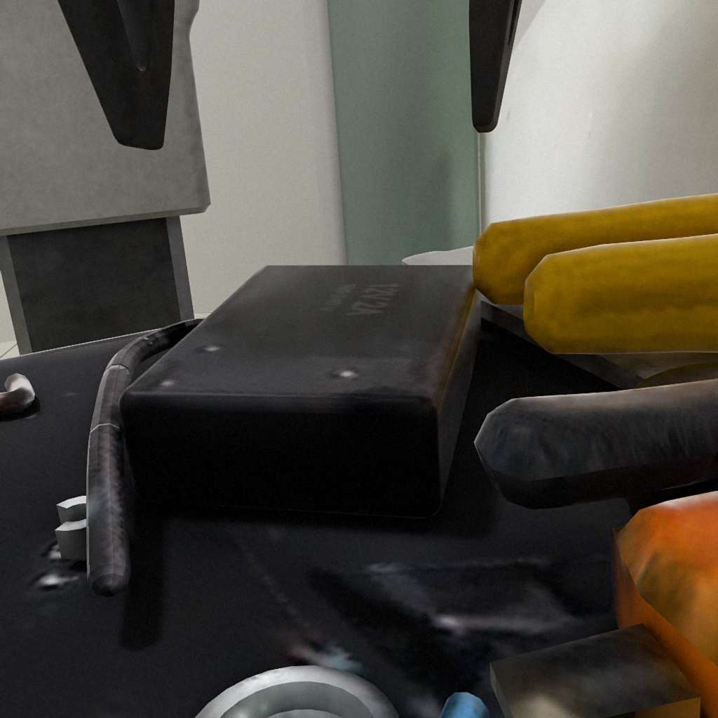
Quick one: depth of the yellow handled pliers at (583, 262) in centimeters? Don't use digits.
=> fifteen centimetres
Which is closest to the camera between the black handle at (610, 440) and the bent offcut at (19, 388)?
=> the black handle
Distance of the point at (104, 191) from the lens in centimeters? Don't use digits.
=> fifty-two centimetres
